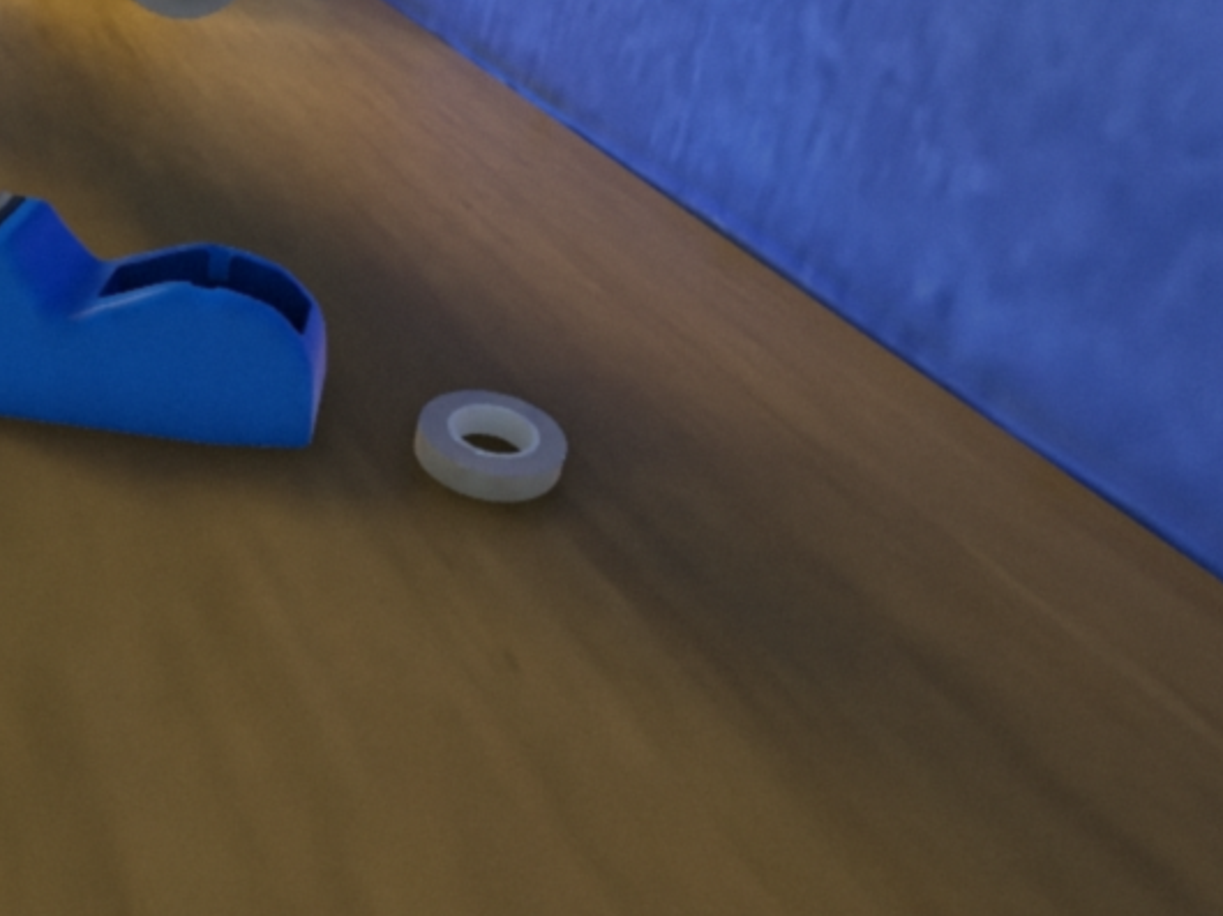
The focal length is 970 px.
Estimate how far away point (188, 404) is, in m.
0.283
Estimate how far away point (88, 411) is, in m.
0.279
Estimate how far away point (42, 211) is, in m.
0.286
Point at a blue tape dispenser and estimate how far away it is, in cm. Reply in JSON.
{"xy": [116, 368], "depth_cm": 27.6}
